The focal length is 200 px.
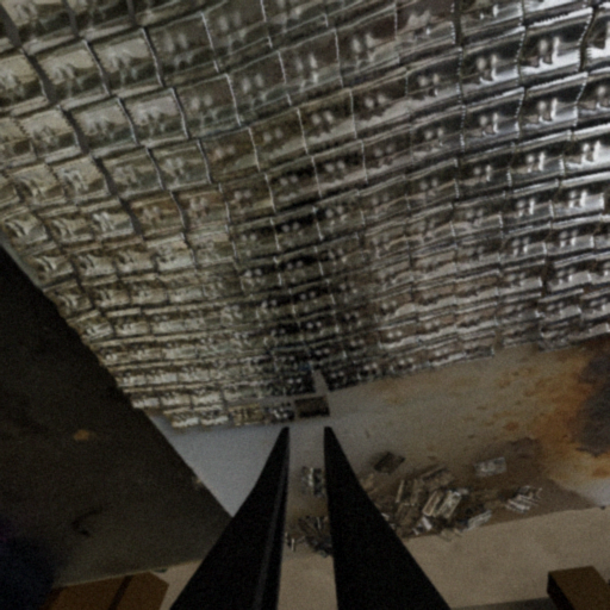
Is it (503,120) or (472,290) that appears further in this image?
(472,290)

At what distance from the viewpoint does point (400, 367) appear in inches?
4.08

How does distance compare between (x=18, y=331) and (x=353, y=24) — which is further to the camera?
(x=18, y=331)

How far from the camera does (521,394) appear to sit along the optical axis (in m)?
0.109

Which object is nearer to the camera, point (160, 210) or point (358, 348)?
point (160, 210)

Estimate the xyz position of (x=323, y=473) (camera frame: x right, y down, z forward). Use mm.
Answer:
(12, 107, 129)

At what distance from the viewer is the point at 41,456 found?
17.6 centimetres

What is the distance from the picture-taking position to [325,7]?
0.198 feet

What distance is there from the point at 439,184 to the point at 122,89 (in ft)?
0.370

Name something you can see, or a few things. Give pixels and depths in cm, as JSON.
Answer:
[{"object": "metal clip", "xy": [491, 130], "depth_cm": 6.9}]

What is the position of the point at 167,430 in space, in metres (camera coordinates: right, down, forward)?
(-0.083, 0.076, 0.124)

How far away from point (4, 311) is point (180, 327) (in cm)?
13.2

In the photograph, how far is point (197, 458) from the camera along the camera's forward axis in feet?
0.432

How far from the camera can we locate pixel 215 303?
92 millimetres

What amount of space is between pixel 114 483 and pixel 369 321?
271 mm

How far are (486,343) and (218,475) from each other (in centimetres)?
17.9

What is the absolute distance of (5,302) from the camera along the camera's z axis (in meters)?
0.125

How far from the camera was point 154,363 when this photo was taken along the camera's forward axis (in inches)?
4.13
